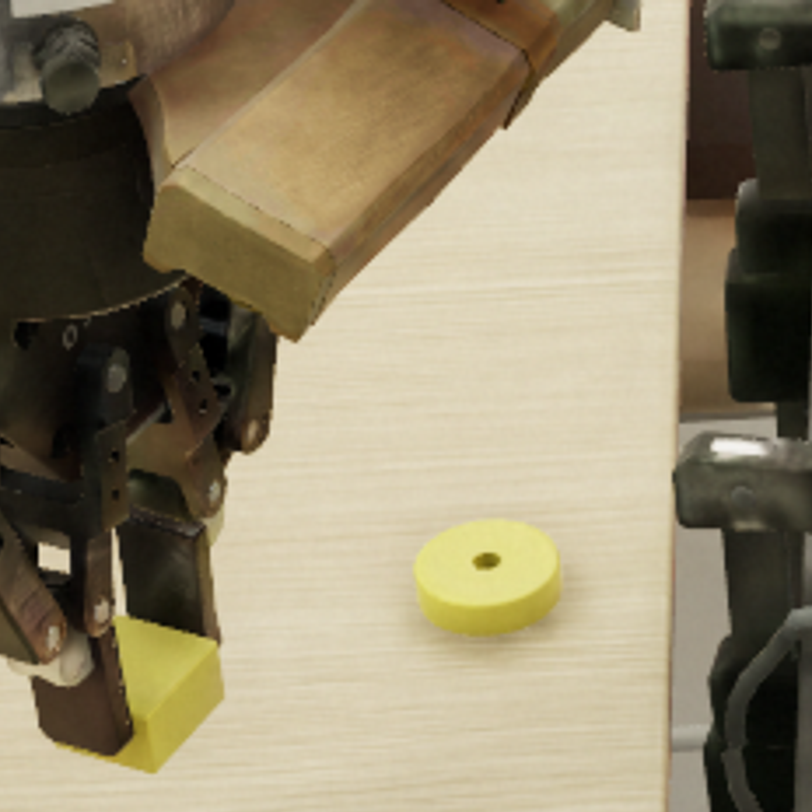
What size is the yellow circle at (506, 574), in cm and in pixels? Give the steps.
Physical size: about 3.6 cm
Edge pixels: (416, 590), (559, 566)
Size in the image = sqrt((559 - 416)^2 + (590 - 566)^2) = 145 px
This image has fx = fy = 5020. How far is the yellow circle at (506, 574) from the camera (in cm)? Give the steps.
Depth = focal length * physical size / size in the image = 5020 * 3.6 / 145 = 124.6 cm
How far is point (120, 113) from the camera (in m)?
1.021
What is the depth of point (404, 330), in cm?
134.9
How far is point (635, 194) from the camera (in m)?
1.396
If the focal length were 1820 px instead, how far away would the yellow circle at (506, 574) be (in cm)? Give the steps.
Depth = focal length * physical size / size in the image = 1820 * 3.6 / 145 = 45.2 cm
